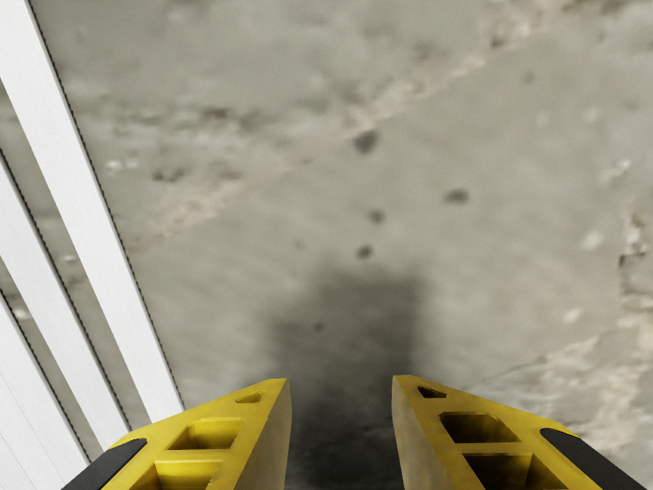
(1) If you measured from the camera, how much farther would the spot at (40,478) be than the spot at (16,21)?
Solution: about 6.8 cm
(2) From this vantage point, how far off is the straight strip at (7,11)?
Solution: about 8.7 cm
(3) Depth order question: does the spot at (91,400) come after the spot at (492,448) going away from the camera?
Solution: yes
